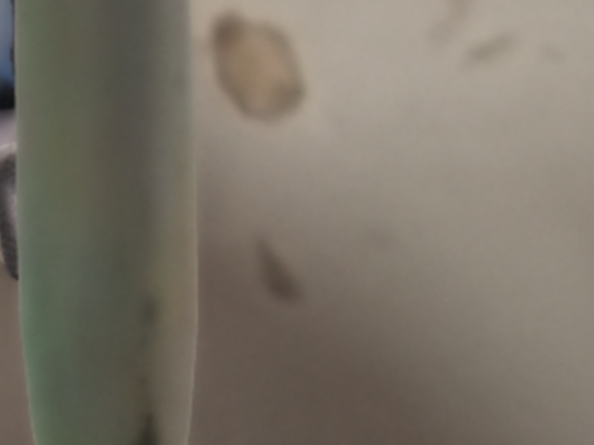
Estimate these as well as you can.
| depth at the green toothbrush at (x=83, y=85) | 0.072 m. |
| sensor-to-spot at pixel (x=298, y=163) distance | 0.207 m. |
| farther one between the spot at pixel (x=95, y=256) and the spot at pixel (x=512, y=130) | The spot at pixel (x=512, y=130). |
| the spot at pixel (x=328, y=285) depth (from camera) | 0.214 m. |
